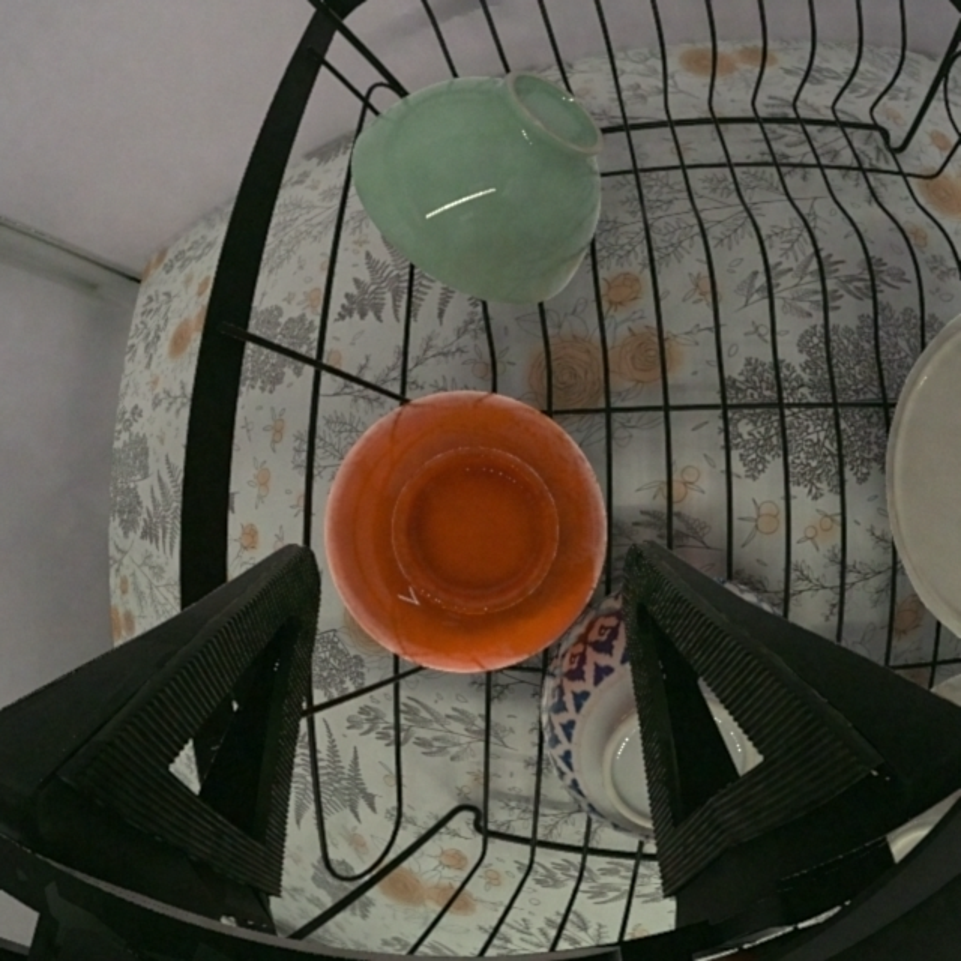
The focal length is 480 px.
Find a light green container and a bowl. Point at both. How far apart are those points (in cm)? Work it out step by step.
Light green container: at (512, 227), depth ~ 15.4 cm
Bowl: at (460, 493), depth ~ 14.2 cm
Offset across the image ~ 9.6 cm
Depth offset = 15.4 - 14.2 = 1.2 cm
Distance = sqrt(offset across the image**2 + depth offset**2) = sqrt(9.6**2 + 1.2**2) = 9.7 cm
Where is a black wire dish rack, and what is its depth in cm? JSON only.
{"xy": [200, 493], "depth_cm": 11.1}
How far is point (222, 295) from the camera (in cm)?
11.5
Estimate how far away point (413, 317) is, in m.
0.274
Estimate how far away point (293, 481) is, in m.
0.296
